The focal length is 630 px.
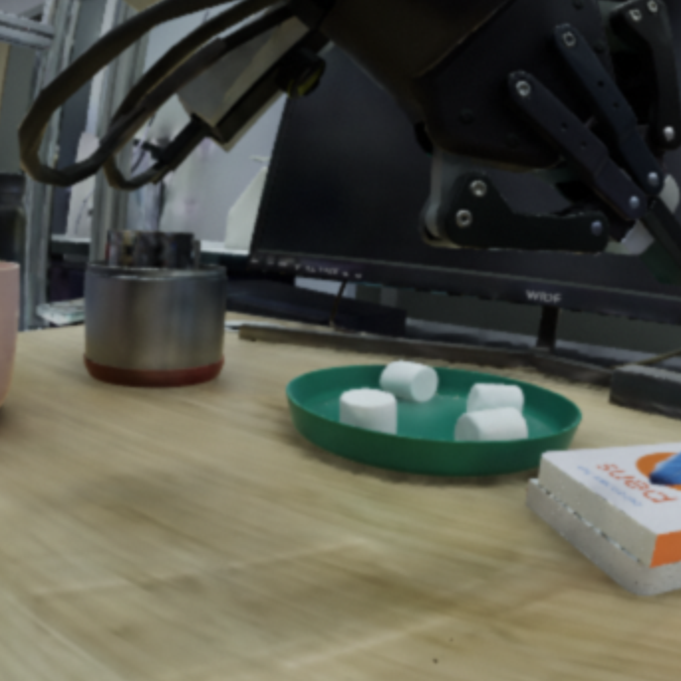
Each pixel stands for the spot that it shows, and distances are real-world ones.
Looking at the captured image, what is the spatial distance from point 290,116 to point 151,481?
1.943 ft

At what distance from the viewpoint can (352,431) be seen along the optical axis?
1.022 ft

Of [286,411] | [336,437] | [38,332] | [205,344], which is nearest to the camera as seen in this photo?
[336,437]

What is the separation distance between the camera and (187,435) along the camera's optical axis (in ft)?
1.147

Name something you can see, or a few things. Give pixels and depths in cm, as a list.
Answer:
- silver metal cup (139, 340): 43.3 cm
- black block (660, 400): 44.2 cm

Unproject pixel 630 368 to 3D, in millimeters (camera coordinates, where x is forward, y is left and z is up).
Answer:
(481, -240, -23)

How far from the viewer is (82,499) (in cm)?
25.3

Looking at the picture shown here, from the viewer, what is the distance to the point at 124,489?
26.8 cm

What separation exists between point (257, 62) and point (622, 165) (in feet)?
0.465

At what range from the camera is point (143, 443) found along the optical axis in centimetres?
33.0

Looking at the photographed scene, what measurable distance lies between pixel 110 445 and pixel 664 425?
377 millimetres

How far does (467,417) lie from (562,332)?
166.9cm

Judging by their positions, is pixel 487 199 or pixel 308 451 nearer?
pixel 487 199

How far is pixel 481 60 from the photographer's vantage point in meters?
0.175

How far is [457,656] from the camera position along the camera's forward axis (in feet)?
0.536

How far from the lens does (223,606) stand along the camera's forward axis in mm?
185

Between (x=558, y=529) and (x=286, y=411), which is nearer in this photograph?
(x=558, y=529)

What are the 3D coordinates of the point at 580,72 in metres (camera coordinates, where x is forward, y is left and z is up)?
(0.176, -0.074, 0.086)
